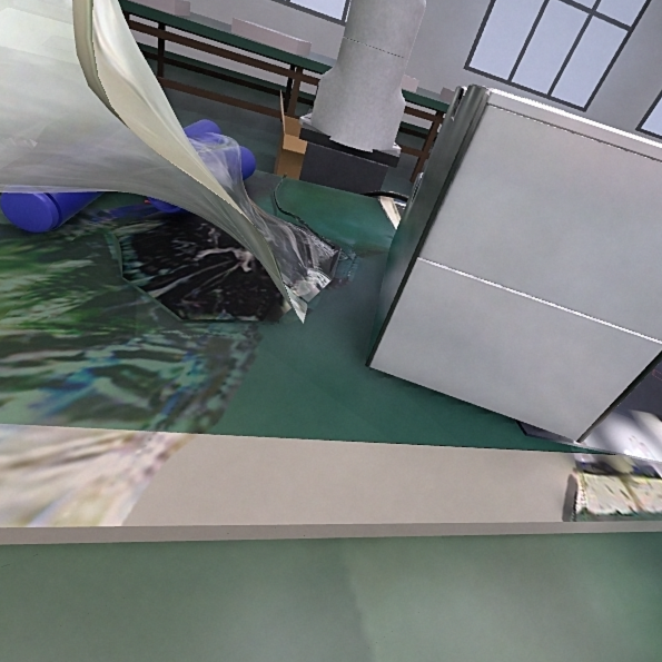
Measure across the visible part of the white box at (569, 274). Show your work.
Actual span ≈ 14.8 cm
Edges: (517, 420), (621, 130)
Span in pixels = √((621 - 517)² + (420 - 130)²) = 308 px
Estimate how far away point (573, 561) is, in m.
0.173
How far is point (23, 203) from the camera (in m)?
0.220
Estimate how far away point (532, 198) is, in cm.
15.6
